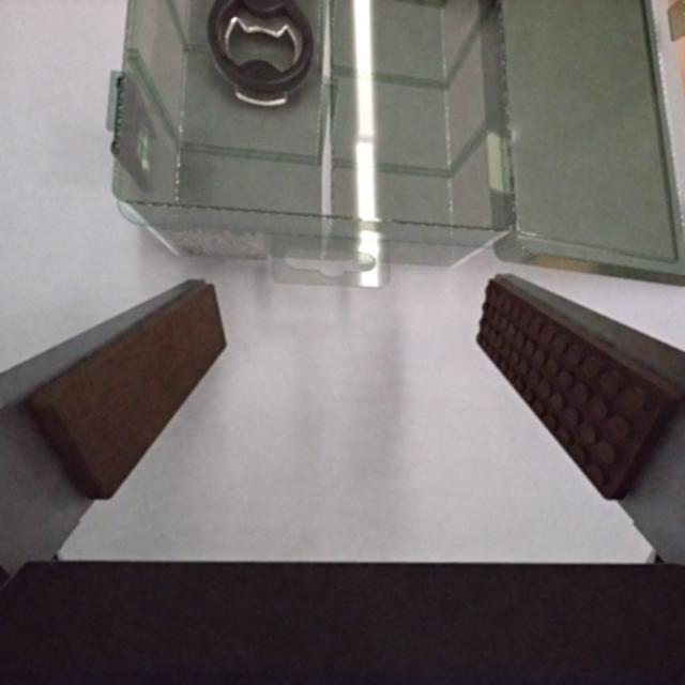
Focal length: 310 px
I'd like the distance from the camera to the spot at (x=290, y=17). A rough figure will do.
~14 cm.

How far is the spot at (x=0, y=242) to the black bottle opener at (x=225, y=14)? A rough figure will do.
~13 cm.

dist the spot at (x=290, y=17) to the spot at (x=573, y=569)? A rough figure will do.
~20 cm.

how far between the spot at (x=265, y=276) and the spot at (x=224, y=310)
A rough figure will do.
~2 cm.

From the camera, how far is the black bottle opener at (x=225, y=14)? A rough figure will do.
~13 cm.

In this picture, how far from the camera is the spot at (x=265, y=276)? A rough figure will do.
~13 cm.

